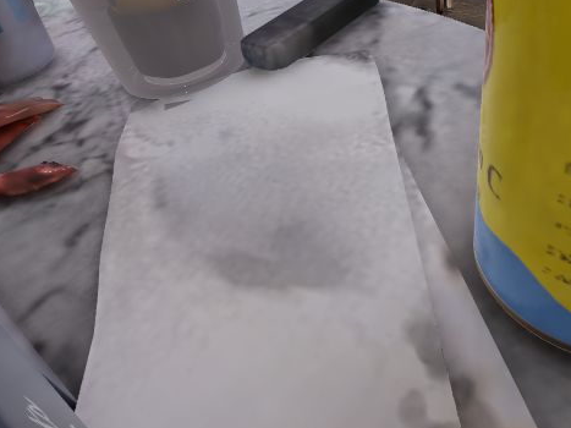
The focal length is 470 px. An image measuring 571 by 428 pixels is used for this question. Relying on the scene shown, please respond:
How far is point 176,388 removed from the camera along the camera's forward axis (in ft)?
0.505

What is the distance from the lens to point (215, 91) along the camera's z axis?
293 mm

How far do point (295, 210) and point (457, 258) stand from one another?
6.9 centimetres

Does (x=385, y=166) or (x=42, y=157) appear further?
(x=42, y=157)

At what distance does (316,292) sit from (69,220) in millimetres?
135

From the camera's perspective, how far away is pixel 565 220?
0.330 ft

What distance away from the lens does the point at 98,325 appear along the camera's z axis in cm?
17.9

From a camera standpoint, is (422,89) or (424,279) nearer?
(424,279)

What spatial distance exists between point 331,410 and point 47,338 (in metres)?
0.114

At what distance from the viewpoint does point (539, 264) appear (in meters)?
0.116

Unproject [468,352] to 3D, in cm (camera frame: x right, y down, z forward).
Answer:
(5.8, 4.3, 14.1)

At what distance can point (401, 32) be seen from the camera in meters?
0.304

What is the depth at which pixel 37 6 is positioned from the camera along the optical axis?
0.504 metres

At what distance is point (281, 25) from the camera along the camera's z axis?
0.304m

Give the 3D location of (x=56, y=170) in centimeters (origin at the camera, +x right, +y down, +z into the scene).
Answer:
(-11.6, -2.4, 26.1)

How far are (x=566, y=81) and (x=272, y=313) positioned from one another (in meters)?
0.117

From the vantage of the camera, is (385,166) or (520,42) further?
(385,166)
